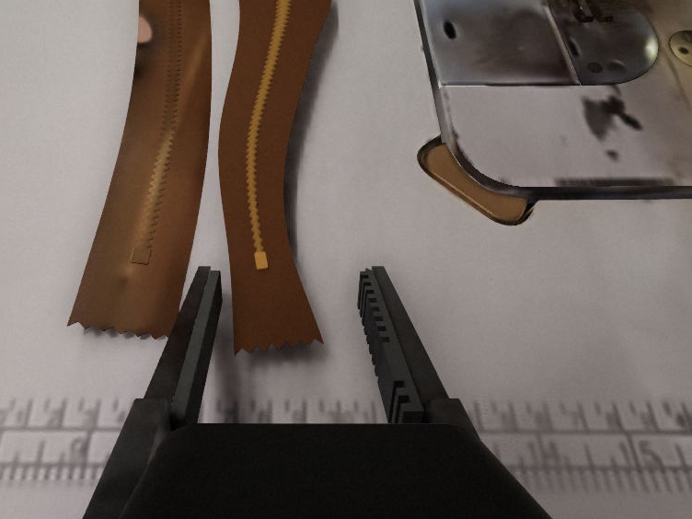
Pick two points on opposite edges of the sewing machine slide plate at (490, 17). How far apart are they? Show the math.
True size ≈ 5.8 cm
Opposite edges: (427, 36), (558, 32)
Size in pixels = √((558 - 427)² + (36 - 32)²) = 131 px
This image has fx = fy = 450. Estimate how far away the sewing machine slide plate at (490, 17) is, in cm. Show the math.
Depth = focal length · true size / size in pixels = 450 · 5.8 / 131 = 19.9 cm
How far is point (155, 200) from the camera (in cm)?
15.7
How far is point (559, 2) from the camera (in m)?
0.21
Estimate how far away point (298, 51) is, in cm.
17.7
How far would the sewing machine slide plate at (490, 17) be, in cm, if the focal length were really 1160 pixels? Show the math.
Depth = focal length · true size / size in pixels = 1160 · 5.8 / 131 = 51.4 cm
